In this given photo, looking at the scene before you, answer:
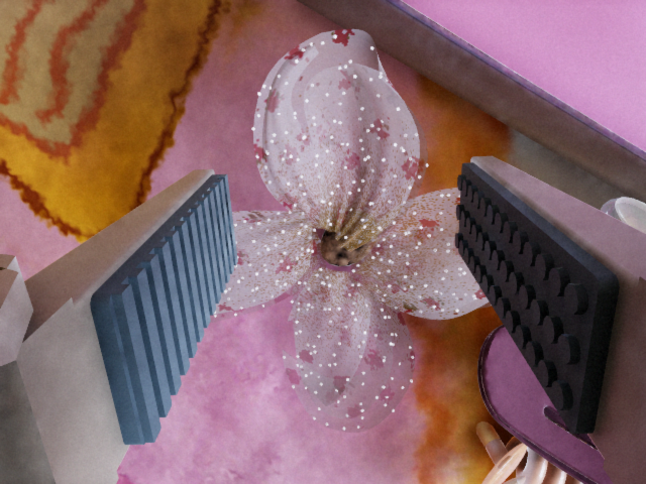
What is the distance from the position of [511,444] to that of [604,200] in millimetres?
79

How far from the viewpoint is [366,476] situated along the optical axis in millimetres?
162

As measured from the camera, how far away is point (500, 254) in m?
0.07

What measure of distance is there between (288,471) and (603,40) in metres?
0.16

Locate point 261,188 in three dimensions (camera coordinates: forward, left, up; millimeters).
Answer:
(157, 19, 17)

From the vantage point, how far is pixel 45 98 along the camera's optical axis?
16.3cm

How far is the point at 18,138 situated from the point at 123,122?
3.7cm

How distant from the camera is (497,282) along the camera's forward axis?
7.9 cm

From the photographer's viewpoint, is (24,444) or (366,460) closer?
(24,444)

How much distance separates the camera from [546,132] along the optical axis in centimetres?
12.9

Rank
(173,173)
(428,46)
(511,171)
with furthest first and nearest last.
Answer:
(173,173)
(428,46)
(511,171)

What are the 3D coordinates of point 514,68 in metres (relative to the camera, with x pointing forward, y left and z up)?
(0.138, -0.053, 0.049)

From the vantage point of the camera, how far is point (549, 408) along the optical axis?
134 millimetres

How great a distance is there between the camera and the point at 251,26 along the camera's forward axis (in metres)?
0.15

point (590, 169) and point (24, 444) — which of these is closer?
point (24, 444)

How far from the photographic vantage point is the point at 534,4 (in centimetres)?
13.6

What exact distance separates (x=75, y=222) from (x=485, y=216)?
0.14m

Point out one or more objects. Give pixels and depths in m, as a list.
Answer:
- grey box [455, 56]: 0.115 m
- sheer hair accessory [354, 179]: 0.142 m
